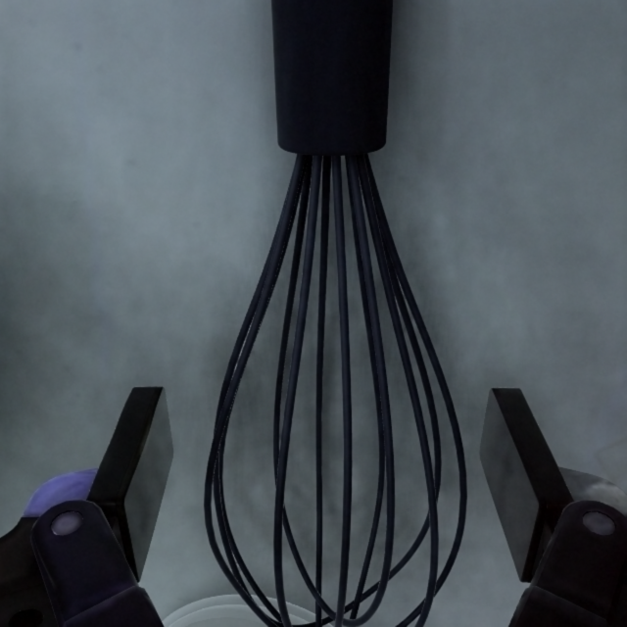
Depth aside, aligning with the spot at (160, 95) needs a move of 4 cm left and 7 cm up.
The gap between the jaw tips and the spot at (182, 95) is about 8 cm.
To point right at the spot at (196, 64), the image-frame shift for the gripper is up.
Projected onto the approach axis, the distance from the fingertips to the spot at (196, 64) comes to 2 cm.
